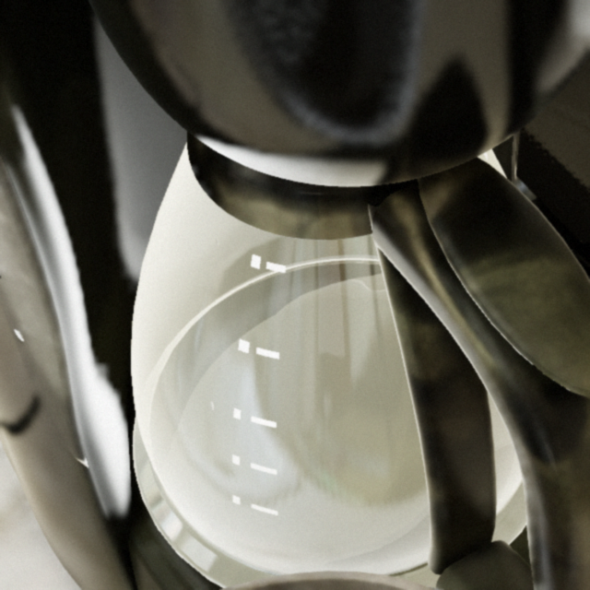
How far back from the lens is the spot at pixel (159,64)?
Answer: 25.6 cm
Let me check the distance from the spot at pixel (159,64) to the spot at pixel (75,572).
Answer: 24.2 cm
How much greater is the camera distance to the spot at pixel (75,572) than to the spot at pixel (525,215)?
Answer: 17.2 cm
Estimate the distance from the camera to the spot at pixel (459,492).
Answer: 35.6 cm
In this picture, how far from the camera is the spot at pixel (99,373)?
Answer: 39.8 cm
